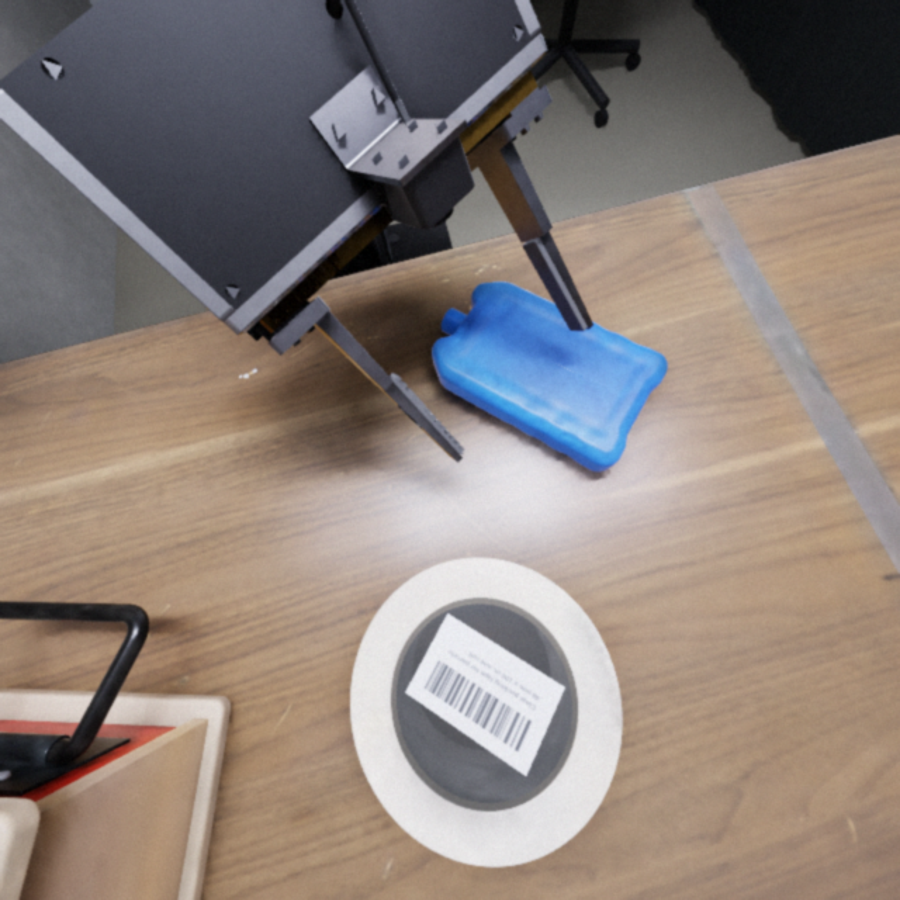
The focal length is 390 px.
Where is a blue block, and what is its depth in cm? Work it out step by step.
Position in the image: (596, 404)
Edges: (445, 314), (636, 418)
Apparent span = sqrt((636 - 445)^2 + (418 - 314)^2) = 217 px
Physical span: about 13.8 cm
Distance = focal length * physical span / apparent span = 390 * 13.8 / 217 = 24.8 cm
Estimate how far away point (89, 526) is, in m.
0.253
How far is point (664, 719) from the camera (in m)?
0.203
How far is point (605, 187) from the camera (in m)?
1.438
